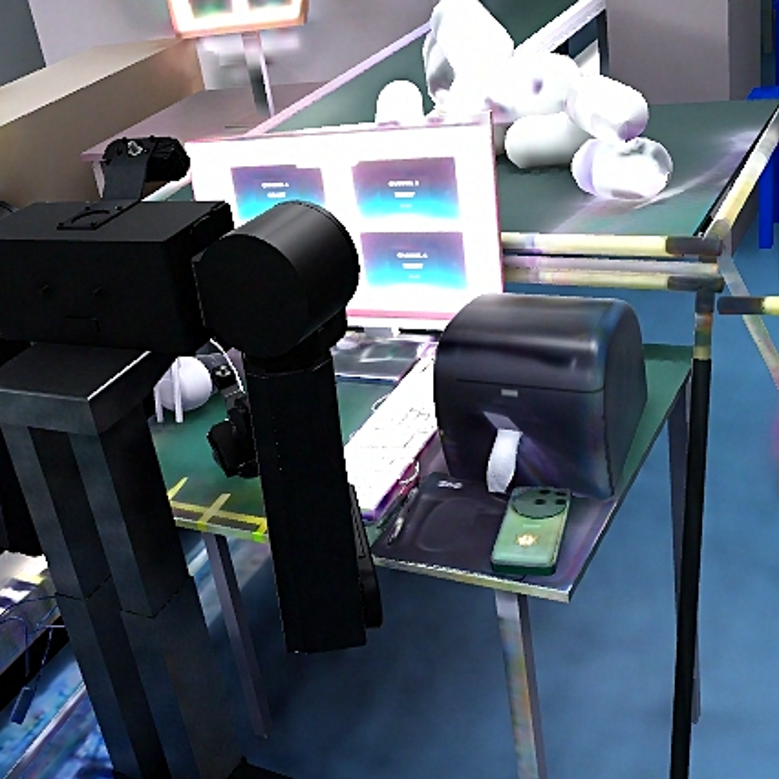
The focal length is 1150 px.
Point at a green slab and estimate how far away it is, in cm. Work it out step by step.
Pixel: (529, 525)
Edge pixels: (501, 523), (563, 537)
Size in pixels = √((563 − 501)² + (537 − 523)²) = 64 px
Actual size ≈ 7.8 cm
Distance = focal length × actual size ÷ size in pixels = 1150 × 7.8 ÷ 64 = 140.2 cm
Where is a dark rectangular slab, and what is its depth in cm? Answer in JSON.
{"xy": [381, 357], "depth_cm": 191.0}
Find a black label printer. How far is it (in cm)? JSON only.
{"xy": [540, 353], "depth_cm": 142.2}
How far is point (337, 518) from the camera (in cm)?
112.9
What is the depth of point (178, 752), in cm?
127.9
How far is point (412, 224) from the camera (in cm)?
174.4
